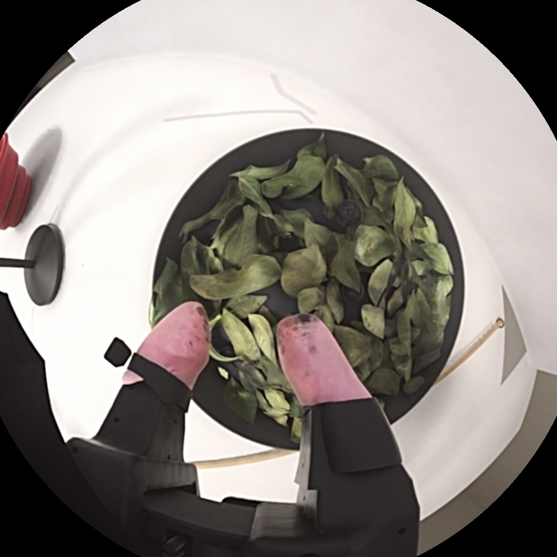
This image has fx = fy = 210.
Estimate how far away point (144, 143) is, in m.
0.136
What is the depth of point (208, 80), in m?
0.139
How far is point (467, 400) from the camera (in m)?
0.167
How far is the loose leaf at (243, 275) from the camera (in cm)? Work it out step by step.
Actual size: about 4.8 cm
Edges: (195, 291), (278, 264)
Size in the image = sqrt((278 - 195)^2 + (291 - 264)^2) = 87 px
Depth = focal length * actual size / size in the image = 210 * 4.8 / 87 = 11.6 cm
